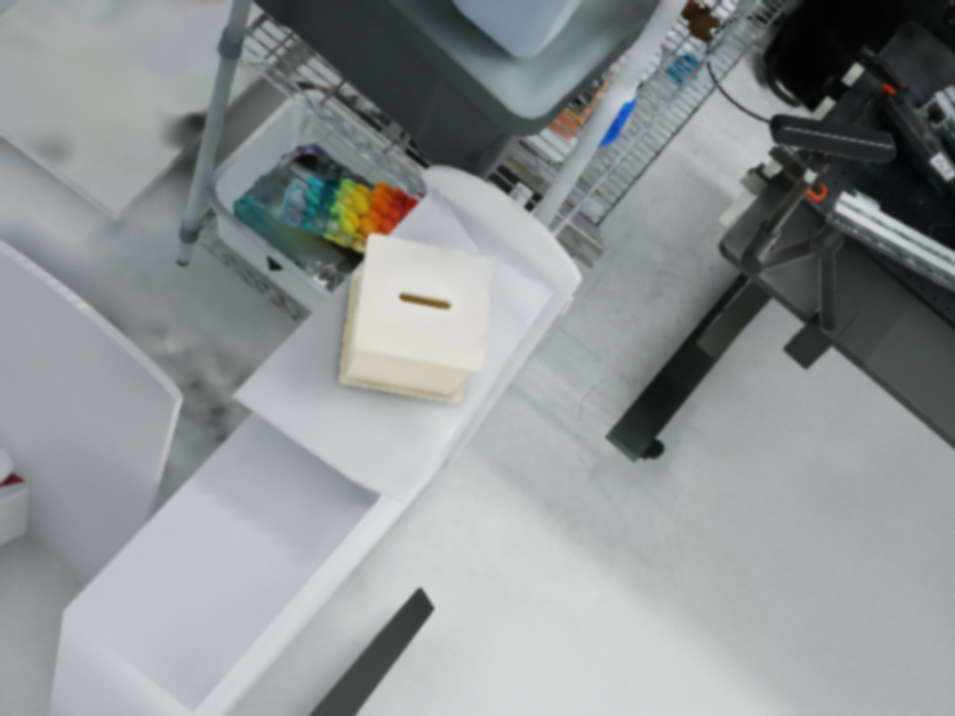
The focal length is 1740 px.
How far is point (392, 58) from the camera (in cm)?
238.4
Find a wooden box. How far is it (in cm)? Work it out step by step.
Pixel: (412, 309)
Endpoints: (404, 394), (430, 245)
Apparent span = √((430 − 404)² + (394 − 245)²) = 151 px
True span ≈ 19.7 cm
Distance = focal length × true span ÷ apparent span = 1740 × 19.7 ÷ 151 = 227.0 cm
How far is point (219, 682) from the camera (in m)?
2.183
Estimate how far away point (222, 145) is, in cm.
324.2
